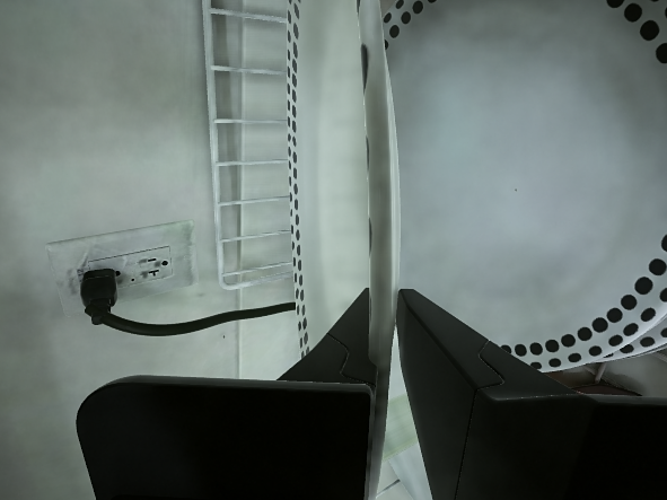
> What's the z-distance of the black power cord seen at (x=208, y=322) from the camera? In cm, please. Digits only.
34.6
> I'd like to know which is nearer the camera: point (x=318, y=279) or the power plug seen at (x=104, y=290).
point (x=318, y=279)
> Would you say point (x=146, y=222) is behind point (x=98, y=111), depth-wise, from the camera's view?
Yes
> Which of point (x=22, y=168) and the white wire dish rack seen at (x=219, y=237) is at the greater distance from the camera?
white wire dish rack seen at (x=219, y=237)
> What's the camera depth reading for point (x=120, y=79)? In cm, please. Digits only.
28.6
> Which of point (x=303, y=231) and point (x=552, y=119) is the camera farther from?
point (x=303, y=231)
